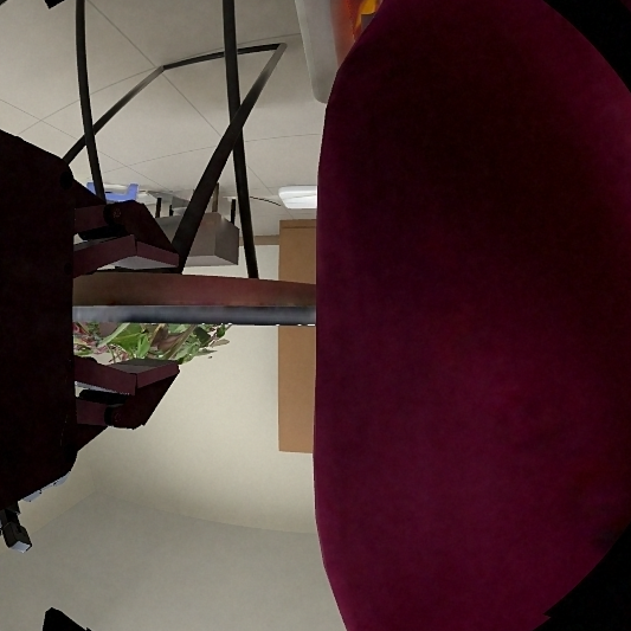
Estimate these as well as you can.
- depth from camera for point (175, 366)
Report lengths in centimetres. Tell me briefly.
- Its depth is about 15.2 centimetres.
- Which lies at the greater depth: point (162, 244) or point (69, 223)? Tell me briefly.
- Point (162, 244).
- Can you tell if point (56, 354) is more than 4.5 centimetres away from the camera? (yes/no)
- yes
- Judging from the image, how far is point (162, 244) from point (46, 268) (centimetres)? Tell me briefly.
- My estimate is 8.2 centimetres.
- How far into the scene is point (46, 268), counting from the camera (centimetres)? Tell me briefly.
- 6.1 centimetres from the camera.
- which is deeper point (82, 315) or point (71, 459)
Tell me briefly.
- Point (82, 315) is the more distant one.
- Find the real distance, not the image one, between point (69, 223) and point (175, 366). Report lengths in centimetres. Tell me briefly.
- I'd say 9.8 centimetres.
